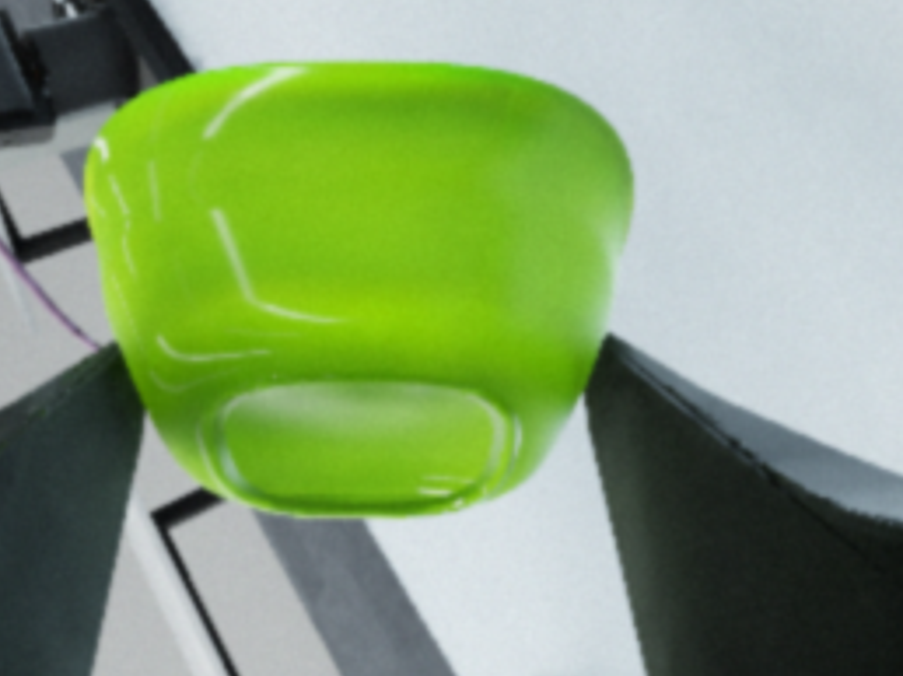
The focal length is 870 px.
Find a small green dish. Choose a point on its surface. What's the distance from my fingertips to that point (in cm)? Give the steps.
Where the fingertips would meet: at (362, 326), depth ≈ 14.8 cm
Small green dish: at (320, 348), depth ≈ 11.9 cm
Forward = object depth - fingertip depth = 11.9 - 14.8 = -2.9 cm
Right of the fingertips ≈ -0.5 cm
Down from the fingertips ≈ 0.3 cm
Total distance = sqrt(forward^2 + right^2 + down^2) = sqrt((-2.9)^2 + (-0.5)^2 + 0.3^2) = 3.0 cm
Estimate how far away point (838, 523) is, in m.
0.08
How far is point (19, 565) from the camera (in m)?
0.10
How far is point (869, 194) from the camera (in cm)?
20.7
